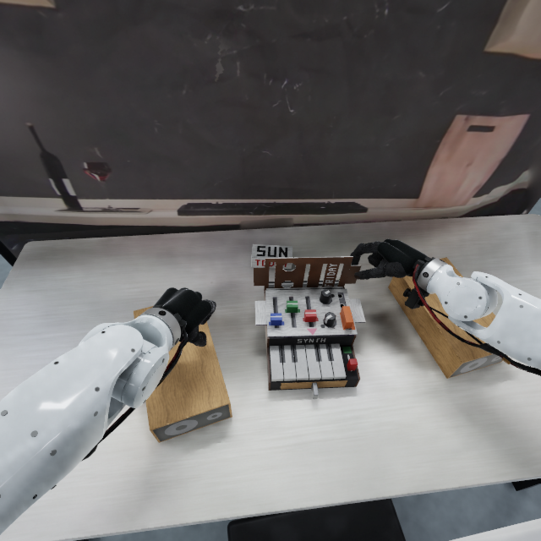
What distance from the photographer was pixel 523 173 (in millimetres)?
1126

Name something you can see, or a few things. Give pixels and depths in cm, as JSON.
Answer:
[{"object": "brown panel", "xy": [348, 270], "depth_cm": 81.9}, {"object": "synth", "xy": [297, 362], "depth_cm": 75.6}]

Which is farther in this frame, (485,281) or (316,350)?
(316,350)

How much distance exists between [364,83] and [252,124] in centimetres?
28.4

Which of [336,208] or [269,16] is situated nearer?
[269,16]

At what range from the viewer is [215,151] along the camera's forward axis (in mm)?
929

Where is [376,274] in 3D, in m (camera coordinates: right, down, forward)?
(0.228, 0.008, 0.767)

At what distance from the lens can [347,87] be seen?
2.782 feet

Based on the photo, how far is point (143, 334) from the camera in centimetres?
50.7

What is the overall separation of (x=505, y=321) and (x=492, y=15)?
0.667m

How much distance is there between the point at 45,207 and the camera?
38.90 inches

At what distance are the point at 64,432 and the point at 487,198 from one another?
1311 mm

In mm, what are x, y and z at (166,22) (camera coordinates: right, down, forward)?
(-206, -490, 704)

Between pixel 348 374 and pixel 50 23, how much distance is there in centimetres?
90.9

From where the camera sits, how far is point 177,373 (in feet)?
2.304

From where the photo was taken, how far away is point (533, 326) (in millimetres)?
564

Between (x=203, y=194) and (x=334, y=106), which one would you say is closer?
(x=334, y=106)

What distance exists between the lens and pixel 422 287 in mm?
722
